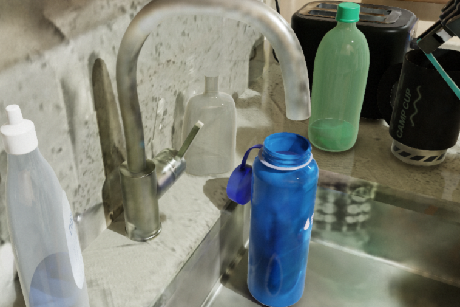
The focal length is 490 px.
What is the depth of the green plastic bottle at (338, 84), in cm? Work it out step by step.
Physical size ≈ 22.3 cm
Opposite edges: (330, 151), (346, 23)
Size in the image = √((346 - 330)² + (151 - 23)²) = 129 px
Distance = focal length · physical size / size in the image = 490 · 22.3 / 129 = 84.7 cm
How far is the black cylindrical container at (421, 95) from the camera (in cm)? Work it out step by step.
Physical size ≈ 16.9 cm
Opposite edges: (384, 72), (446, 152)
Size in the image = √((446 - 384)² + (152 - 72)²) = 101 px
Distance = focal length · physical size / size in the image = 490 · 16.9 / 101 = 82.0 cm
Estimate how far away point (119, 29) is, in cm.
64.7
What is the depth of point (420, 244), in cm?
80.2
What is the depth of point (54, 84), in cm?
56.1
